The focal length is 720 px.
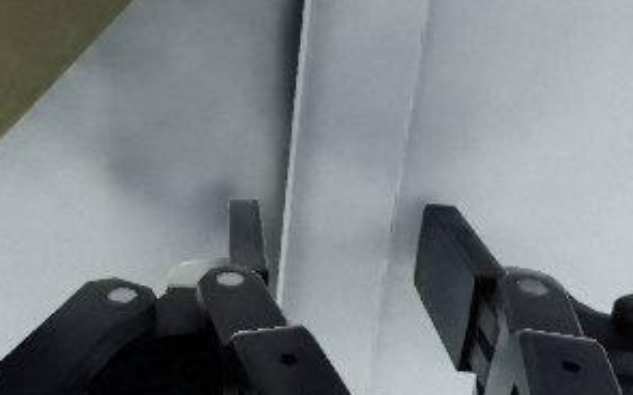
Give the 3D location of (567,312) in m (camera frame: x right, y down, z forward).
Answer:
(0.041, 0.019, 0.125)

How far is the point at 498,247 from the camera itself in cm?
18.9

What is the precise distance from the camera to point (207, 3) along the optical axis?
0.16 m

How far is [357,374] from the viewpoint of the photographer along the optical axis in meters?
0.19

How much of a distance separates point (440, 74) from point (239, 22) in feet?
0.15

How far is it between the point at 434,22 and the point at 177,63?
0.06 metres

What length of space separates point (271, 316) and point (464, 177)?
8.2 centimetres

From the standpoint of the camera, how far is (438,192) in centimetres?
18.1

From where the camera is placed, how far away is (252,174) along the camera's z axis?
181 millimetres

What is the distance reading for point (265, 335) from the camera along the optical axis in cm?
10.2

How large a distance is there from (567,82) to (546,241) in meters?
0.04

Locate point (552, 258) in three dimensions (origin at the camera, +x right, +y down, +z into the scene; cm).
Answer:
(5.9, 1.6, 19.2)

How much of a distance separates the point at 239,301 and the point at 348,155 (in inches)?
2.43

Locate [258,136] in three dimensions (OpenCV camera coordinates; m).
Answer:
(-0.015, -0.015, 0.177)

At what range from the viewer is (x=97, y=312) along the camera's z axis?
11.1cm

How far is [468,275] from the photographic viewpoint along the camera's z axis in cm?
14.3

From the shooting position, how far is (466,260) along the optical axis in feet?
0.48
